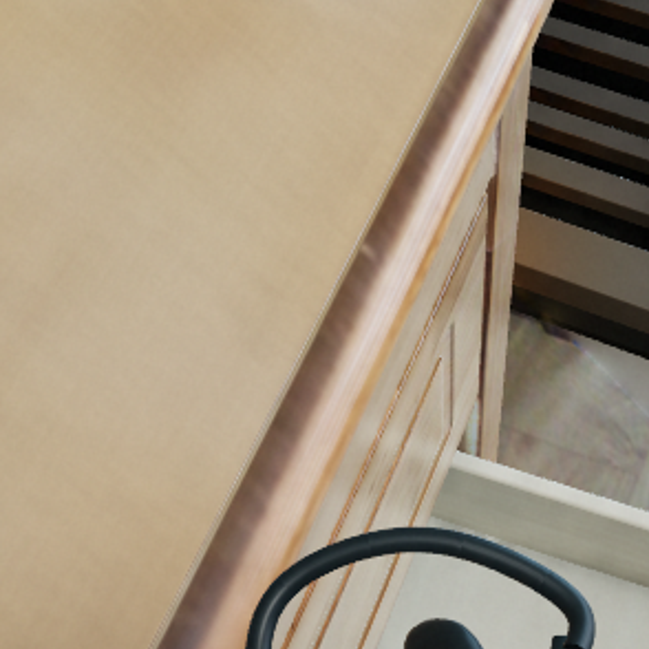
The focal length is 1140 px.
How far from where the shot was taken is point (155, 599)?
0.237 metres

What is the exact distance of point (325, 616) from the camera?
380 mm

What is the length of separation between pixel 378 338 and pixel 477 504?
348 mm

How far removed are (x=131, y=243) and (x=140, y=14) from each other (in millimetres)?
83

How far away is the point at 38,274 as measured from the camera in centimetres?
28.7

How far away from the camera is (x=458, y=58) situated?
1.065 feet

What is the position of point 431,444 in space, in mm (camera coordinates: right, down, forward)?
(44, 50, 466)

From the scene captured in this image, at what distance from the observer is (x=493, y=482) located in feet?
1.899

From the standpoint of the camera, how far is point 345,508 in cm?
35.9

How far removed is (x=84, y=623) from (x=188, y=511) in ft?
0.101

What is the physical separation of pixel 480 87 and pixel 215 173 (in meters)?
0.079

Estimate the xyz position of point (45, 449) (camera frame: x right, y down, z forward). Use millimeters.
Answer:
(-61, 28, 259)

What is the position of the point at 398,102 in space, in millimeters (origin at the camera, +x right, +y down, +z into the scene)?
(20, -60, 310)

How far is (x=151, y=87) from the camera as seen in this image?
320 mm

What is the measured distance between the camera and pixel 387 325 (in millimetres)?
283

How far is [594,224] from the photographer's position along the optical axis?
93.5cm
